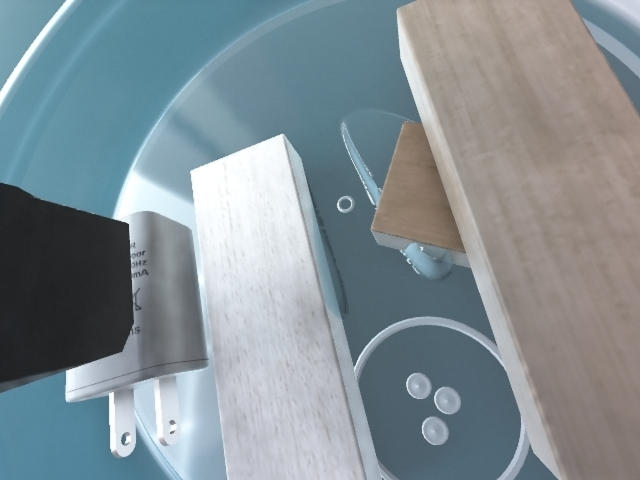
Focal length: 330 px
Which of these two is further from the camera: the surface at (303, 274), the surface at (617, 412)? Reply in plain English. The surface at (303, 274), I'd say.
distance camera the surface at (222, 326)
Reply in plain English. The depth is 8.0 centimeters.
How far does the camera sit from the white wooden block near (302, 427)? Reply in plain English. About 6.9 centimeters.
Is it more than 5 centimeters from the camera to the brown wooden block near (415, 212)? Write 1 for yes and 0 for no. 1
